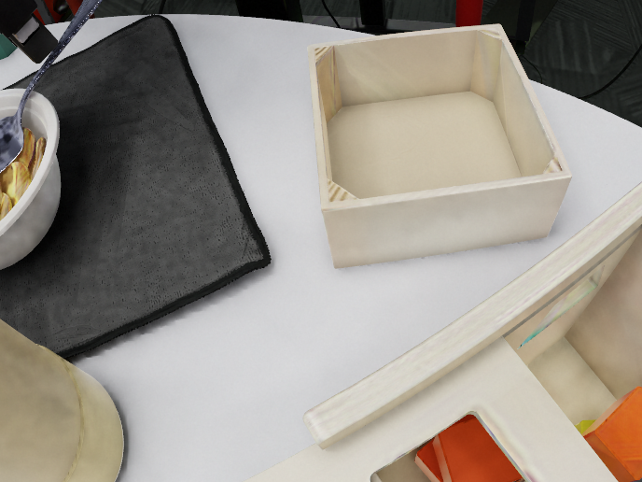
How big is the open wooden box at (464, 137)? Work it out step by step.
True size ≈ 13.1 cm
Edge pixels: (316, 157), (550, 126)
Apparent size = √((550 - 316)² + (157 - 126)²) = 236 px
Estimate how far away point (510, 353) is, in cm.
13.9
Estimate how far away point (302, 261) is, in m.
0.31
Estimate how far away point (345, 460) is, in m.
0.13
